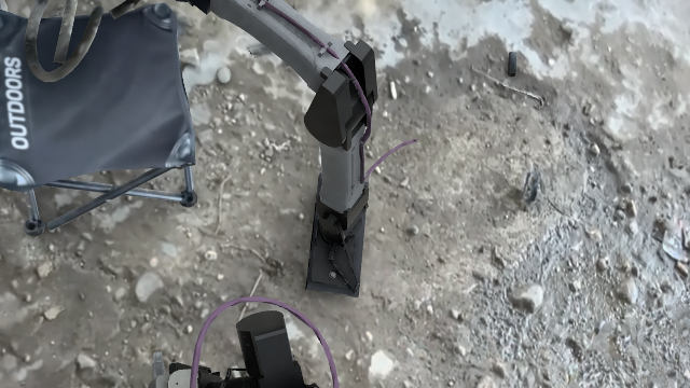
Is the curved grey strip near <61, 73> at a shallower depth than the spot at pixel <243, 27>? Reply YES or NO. NO
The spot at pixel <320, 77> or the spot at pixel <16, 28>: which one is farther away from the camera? The spot at pixel <16, 28>
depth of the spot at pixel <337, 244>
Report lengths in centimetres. ~123.8 centimeters
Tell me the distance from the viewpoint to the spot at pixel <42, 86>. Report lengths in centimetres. ~105.8 centimeters
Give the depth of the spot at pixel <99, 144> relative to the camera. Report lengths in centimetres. ~104.5 centimeters
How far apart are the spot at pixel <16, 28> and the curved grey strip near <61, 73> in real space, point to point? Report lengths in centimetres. ~12.8 centimeters
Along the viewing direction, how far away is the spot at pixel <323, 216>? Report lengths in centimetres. ~113.6 centimeters
